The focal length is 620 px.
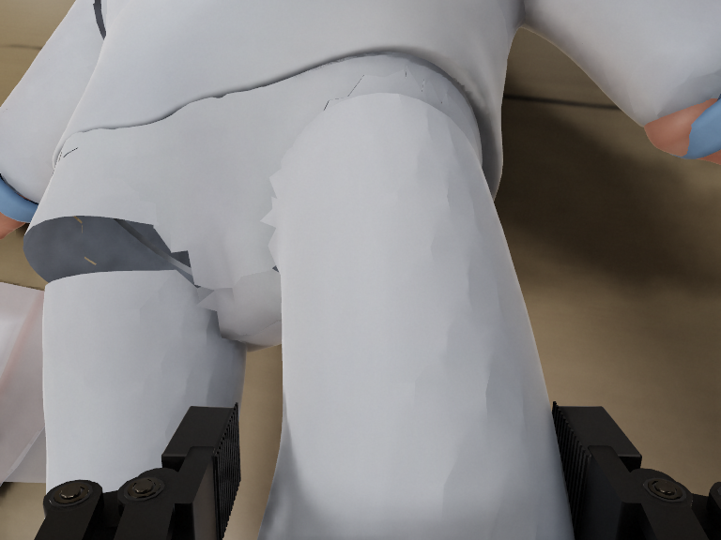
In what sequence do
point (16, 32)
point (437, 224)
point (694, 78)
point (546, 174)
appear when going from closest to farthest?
point (437, 224), point (694, 78), point (546, 174), point (16, 32)

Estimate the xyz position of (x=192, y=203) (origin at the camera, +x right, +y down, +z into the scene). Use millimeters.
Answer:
(-46, -18, 172)

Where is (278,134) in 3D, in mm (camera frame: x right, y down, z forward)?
(-21, -35, 159)

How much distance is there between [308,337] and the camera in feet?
0.385

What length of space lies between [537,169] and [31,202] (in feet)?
0.839

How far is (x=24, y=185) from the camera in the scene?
0.994ft

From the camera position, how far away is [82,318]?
0.575 feet

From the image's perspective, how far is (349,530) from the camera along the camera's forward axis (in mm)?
88

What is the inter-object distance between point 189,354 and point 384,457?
107mm

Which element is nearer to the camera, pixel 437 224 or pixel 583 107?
pixel 437 224

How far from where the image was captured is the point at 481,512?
0.287ft

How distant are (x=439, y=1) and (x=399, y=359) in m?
0.115

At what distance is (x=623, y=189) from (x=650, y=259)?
1.39 inches

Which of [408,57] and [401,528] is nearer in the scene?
[401,528]

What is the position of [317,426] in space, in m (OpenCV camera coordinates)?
(-0.007, 0.025, 0.102)

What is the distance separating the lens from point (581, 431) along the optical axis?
10.5 cm

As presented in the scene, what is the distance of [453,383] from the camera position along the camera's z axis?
9.8 centimetres

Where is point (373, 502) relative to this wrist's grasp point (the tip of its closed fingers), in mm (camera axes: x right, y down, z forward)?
(-4, 1, -31)

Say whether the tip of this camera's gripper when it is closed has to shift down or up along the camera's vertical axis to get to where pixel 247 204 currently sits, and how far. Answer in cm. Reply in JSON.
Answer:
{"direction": "up", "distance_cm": 5.0}

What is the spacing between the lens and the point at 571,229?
0.291 meters

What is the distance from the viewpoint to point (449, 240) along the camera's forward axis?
12.1 cm

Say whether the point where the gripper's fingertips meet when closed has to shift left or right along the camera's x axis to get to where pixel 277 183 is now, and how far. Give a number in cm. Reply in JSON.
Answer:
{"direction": "left", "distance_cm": 2.7}

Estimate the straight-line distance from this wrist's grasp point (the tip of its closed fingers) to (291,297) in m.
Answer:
0.036

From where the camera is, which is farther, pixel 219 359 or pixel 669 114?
pixel 669 114

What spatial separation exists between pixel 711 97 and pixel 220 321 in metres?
0.185

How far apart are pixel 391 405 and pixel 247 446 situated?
0.697ft

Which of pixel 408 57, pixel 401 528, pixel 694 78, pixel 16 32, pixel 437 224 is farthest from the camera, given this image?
pixel 16 32
